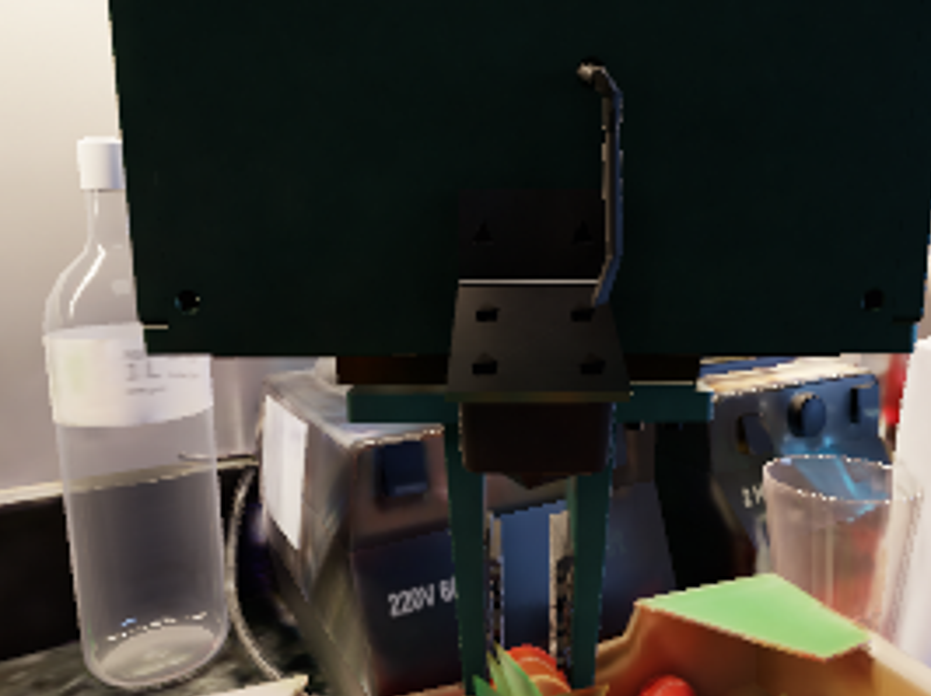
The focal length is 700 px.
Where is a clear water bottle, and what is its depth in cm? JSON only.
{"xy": [127, 480], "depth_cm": 38.0}
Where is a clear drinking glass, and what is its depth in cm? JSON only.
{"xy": [855, 564], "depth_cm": 34.9}
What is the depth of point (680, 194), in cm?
12.8
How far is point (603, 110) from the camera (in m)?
0.126
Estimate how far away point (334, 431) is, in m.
0.346
